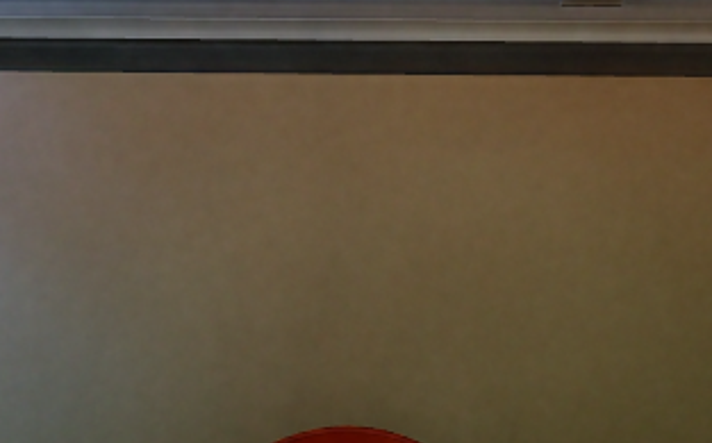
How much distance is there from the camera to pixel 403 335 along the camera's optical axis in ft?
0.55

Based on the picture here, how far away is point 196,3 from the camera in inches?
13.79

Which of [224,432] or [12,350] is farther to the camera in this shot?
[12,350]

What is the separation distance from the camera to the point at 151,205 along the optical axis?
0.23 meters

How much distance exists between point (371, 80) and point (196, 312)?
27.2 centimetres

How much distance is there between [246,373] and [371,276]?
8.4 cm

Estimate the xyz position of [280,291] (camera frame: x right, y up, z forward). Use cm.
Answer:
(-4.3, -4.2, 18.5)

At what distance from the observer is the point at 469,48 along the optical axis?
0.37m

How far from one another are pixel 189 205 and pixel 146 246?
3.9 centimetres

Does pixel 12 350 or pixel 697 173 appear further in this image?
pixel 697 173

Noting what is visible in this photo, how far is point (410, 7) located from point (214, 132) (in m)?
0.22

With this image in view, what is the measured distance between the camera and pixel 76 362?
6.14 inches

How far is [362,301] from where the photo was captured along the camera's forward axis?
0.18 m

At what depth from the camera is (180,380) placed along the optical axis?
15.1cm

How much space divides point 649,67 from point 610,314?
338 millimetres

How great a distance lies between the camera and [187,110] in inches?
12.30

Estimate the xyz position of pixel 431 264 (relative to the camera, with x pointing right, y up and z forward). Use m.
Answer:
(0.044, -0.029, 0.199)

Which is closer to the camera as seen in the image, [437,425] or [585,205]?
[437,425]

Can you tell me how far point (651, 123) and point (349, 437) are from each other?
368 millimetres

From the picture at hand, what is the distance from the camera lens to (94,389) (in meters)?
0.15

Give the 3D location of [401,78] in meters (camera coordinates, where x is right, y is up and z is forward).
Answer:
(0.044, 0.133, 0.355)

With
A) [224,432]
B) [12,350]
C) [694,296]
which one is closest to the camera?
[224,432]

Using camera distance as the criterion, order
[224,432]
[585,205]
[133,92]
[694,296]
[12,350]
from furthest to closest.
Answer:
1. [133,92]
2. [585,205]
3. [694,296]
4. [12,350]
5. [224,432]
